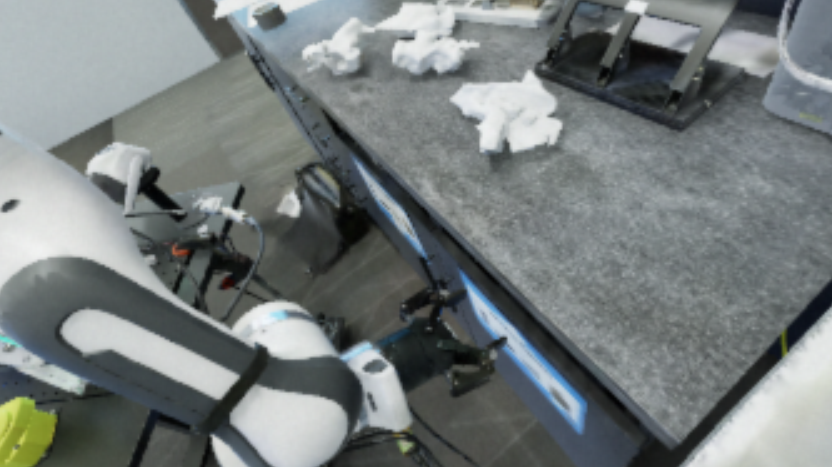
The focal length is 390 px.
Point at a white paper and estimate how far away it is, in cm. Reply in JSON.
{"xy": [231, 6], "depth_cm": 142.4}
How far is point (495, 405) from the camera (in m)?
1.147
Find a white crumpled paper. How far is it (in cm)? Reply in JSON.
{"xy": [528, 126], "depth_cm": 55.6}
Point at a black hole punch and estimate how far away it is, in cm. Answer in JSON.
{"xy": [673, 106], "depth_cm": 52.2}
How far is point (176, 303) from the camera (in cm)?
26.5
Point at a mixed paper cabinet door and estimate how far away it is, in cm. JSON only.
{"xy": [423, 260], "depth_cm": 84.6}
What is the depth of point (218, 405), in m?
0.263
